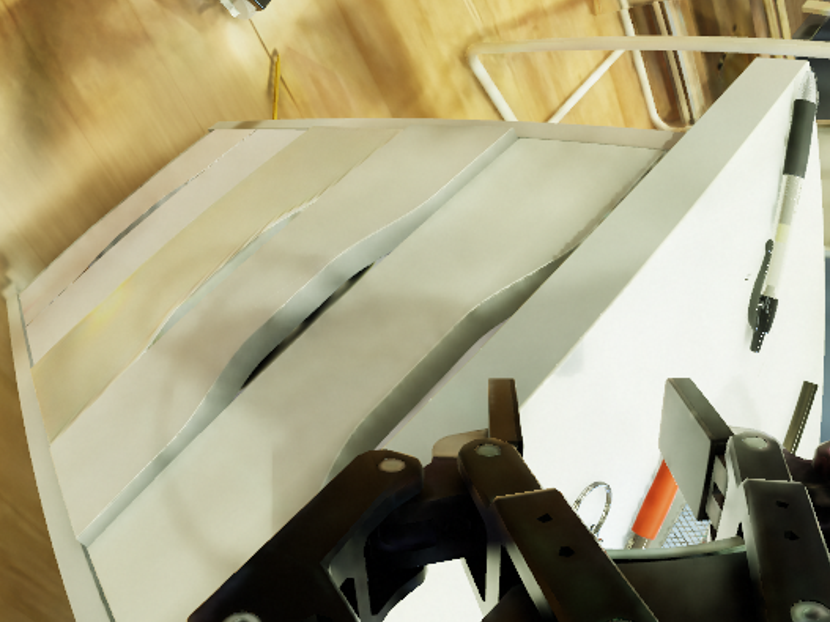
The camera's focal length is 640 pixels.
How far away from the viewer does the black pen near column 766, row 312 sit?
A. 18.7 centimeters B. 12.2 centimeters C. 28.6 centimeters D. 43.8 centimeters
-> C
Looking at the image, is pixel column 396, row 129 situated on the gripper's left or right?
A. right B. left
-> B
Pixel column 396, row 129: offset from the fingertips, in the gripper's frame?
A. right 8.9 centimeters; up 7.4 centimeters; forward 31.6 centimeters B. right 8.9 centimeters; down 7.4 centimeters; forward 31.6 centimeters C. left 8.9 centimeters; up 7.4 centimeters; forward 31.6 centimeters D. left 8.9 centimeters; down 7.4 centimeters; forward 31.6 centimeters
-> C
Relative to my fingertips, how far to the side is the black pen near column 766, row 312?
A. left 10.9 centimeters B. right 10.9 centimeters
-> B
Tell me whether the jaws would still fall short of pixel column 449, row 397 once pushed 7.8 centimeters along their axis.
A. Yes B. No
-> B
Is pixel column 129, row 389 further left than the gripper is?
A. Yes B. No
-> A
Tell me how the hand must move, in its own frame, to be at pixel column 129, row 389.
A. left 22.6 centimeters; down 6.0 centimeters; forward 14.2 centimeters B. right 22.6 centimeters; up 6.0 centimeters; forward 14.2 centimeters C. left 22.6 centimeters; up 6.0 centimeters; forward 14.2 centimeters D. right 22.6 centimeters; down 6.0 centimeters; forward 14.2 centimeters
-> A
